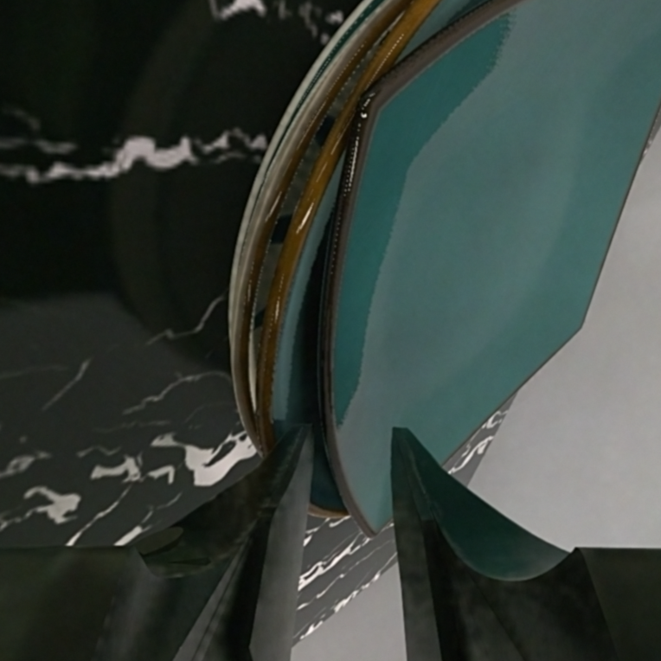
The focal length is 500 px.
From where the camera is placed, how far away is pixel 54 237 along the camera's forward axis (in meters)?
0.122

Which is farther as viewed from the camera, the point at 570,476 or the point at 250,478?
the point at 570,476

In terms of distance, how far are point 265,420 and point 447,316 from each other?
0.095m

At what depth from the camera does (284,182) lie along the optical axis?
0.109 metres

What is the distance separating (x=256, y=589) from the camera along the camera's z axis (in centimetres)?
7.2

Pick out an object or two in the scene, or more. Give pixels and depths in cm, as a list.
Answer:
- teal plate [415, 256]: 15.1 cm

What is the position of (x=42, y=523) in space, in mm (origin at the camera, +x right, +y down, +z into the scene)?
(-90, 60, 170)

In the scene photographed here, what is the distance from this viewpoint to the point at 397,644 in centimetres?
49.5

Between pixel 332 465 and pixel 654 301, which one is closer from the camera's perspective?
pixel 332 465

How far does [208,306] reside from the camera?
6.49 inches

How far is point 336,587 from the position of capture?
42.1 centimetres

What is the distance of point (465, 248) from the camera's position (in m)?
0.171

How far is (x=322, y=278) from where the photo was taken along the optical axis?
0.130 meters

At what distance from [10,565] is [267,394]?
0.280 ft

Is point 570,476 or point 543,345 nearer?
point 543,345

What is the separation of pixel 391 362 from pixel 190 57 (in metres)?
0.108

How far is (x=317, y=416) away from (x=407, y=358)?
1.62 inches

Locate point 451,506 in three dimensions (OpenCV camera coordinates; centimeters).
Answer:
(2.1, 2.9, 8.5)
